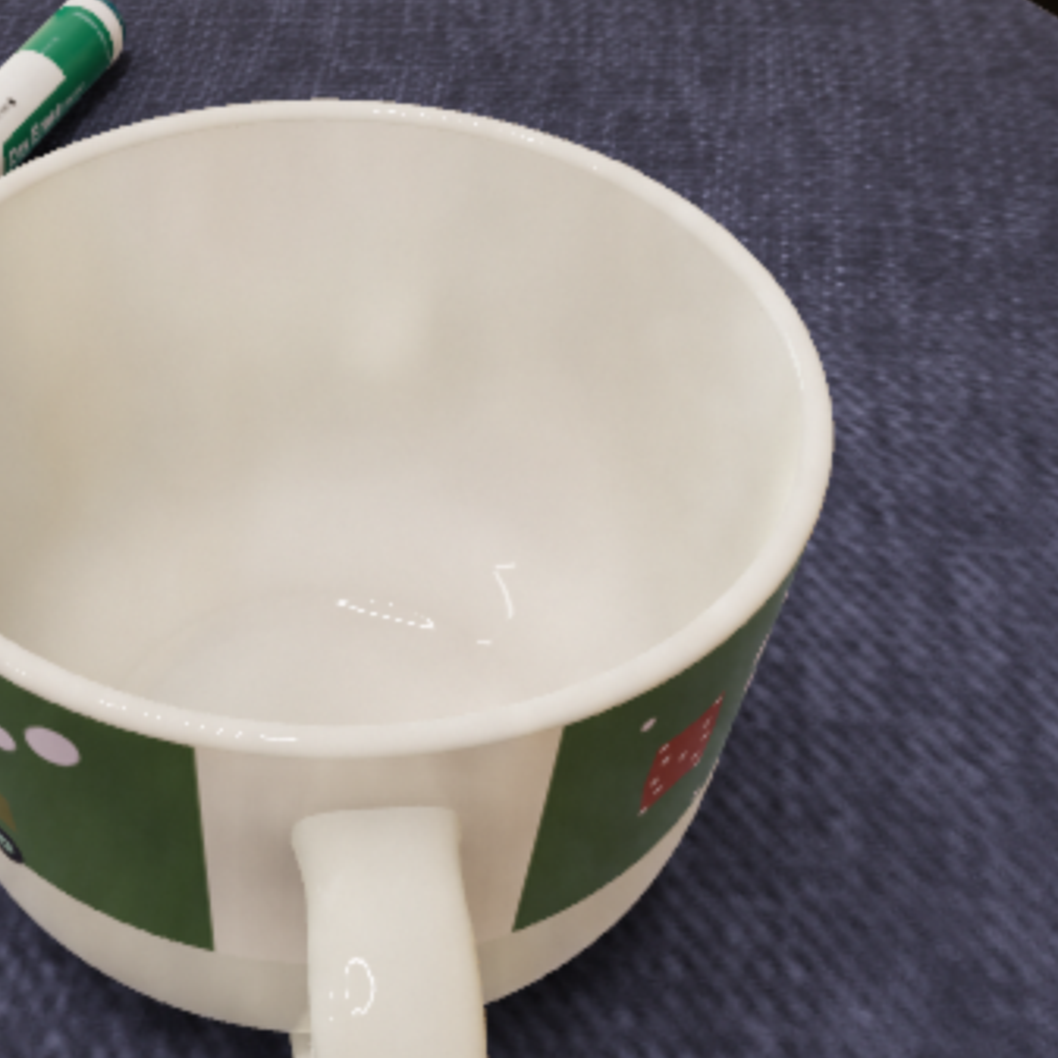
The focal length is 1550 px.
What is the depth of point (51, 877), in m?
0.191
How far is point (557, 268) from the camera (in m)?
0.228
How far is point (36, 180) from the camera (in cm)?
21.2
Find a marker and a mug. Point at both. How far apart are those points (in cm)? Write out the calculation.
Marker: pixel (95, 23), depth ≈ 38.2 cm
Mug: pixel (525, 554), depth ≈ 26.1 cm
Offset in the image plane ≈ 17.0 cm
Depth offset = 38.2 − 26.1 = 12.1 cm
Straight-line distance = √(offset in the image plane² + depth offset²) = √(17.0² + 12.1²) = 20.9 cm
